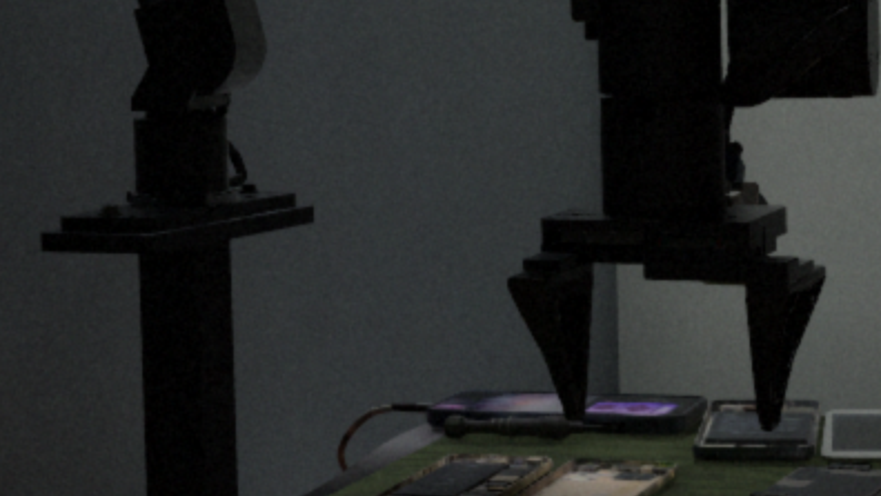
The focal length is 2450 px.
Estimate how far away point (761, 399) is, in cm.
111.4
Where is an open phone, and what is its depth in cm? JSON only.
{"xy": [468, 483], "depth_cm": 137.5}
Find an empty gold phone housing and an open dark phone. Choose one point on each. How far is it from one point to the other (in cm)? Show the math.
Empty gold phone housing: pixel (597, 481), depth ≈ 138.9 cm
Open dark phone: pixel (726, 441), depth ≈ 146.7 cm
Gap across the image ≈ 8.2 cm
Depth gap = 146.7 − 138.9 = 7.8 cm
Straight-line distance = √(gap across the image² + depth gap²) = √(8.2² + 7.8²) = 11.3 cm
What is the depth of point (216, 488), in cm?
163.5
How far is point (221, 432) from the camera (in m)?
1.641
